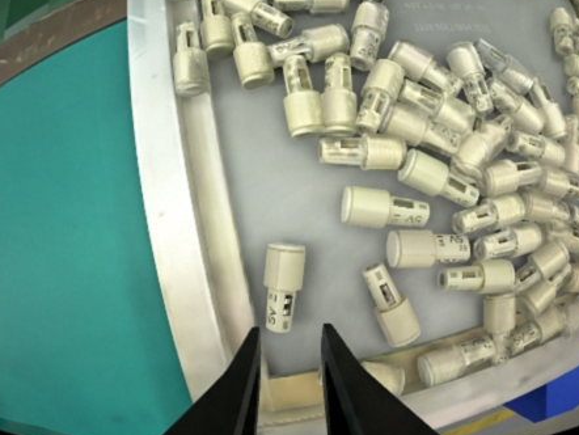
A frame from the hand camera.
The cream plastic component at pixel (x=278, y=261) is less than 210 mm from camera, true? Return JSON.

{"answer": true}

Distance of the spot at pixel (x=556, y=63) from the lens (mm)? Return JSON.

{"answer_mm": 181}

Please tell me whether the spot at pixel (x=535, y=210) or the spot at pixel (x=8, y=170) is farther from the camera. Return JSON.

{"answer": "spot at pixel (x=8, y=170)"}

So how far away from us is the spot at pixel (x=300, y=269) in this picture (mm)? Return JSON.

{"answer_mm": 165}

